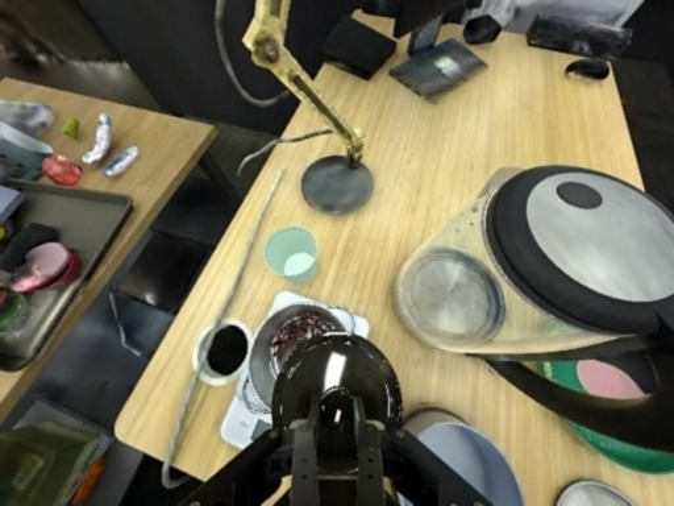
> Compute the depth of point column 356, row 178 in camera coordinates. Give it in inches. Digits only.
16.8
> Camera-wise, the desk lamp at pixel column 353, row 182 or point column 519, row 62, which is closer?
desk lamp at pixel column 353, row 182
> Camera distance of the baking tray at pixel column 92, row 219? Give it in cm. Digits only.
51.3
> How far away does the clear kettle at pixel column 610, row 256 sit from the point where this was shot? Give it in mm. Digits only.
120
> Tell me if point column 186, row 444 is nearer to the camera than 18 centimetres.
no
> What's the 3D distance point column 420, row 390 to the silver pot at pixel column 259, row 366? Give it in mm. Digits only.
223
